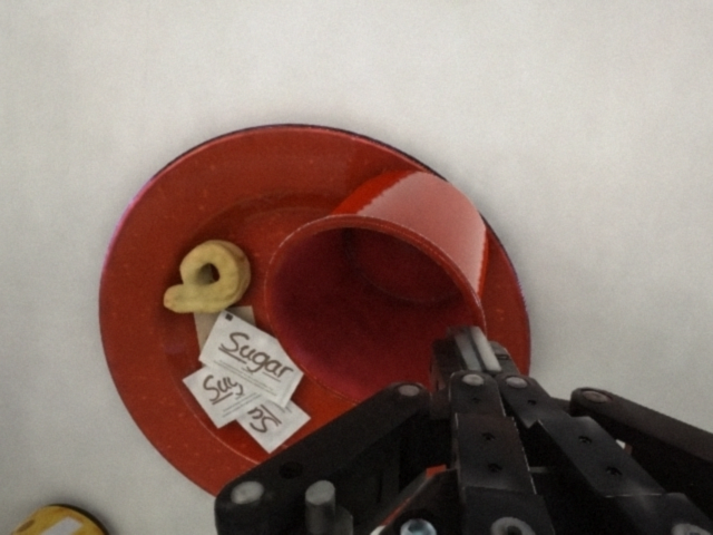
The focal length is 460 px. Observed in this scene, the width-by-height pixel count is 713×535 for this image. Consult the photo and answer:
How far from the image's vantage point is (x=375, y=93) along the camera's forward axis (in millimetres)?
244

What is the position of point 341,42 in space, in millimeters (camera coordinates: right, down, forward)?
(-8, -117, 240)

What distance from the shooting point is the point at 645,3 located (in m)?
0.215

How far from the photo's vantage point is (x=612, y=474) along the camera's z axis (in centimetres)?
8.3

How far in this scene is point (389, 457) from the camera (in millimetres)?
103

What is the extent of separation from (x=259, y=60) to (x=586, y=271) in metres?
0.213

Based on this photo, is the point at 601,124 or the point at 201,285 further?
the point at 201,285

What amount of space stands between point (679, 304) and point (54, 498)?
466mm

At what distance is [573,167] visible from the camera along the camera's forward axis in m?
0.239

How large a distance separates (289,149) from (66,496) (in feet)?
1.106

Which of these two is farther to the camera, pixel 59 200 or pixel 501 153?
pixel 59 200

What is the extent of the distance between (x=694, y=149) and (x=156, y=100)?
0.946 ft

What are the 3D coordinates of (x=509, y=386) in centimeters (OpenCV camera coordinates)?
(4.0, 3.1, 12.1)

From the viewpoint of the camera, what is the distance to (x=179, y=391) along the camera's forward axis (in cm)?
30.2

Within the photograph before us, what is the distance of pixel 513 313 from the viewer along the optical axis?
0.245 metres

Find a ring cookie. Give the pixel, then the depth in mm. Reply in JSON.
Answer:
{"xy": [202, 292], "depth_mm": 273}

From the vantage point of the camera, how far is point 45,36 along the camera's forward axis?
0.263m

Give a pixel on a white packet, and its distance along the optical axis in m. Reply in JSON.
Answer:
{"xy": [236, 337], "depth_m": 0.281}

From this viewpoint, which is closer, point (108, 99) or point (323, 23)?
point (323, 23)
